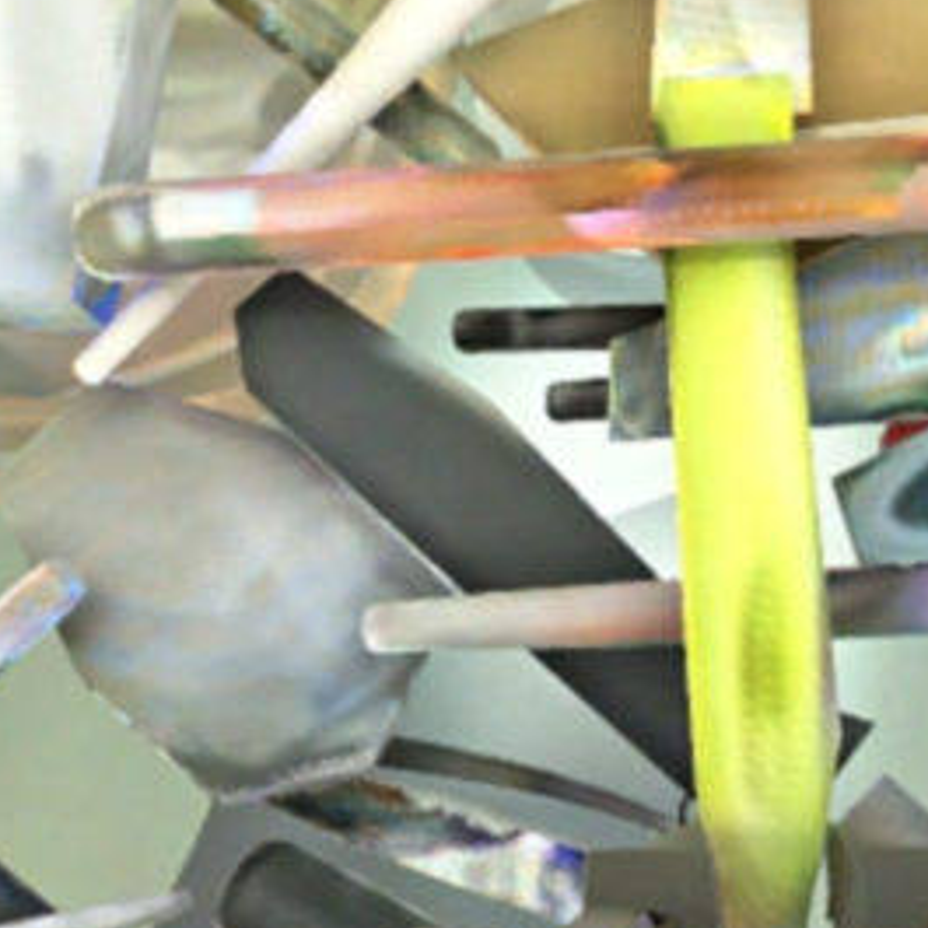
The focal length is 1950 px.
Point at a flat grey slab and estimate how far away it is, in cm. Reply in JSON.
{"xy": [225, 684], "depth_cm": 24.1}
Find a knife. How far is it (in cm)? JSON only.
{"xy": [733, 499], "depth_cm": 22.8}
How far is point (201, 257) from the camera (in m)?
0.232
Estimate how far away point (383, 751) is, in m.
0.245
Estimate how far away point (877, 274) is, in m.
0.247
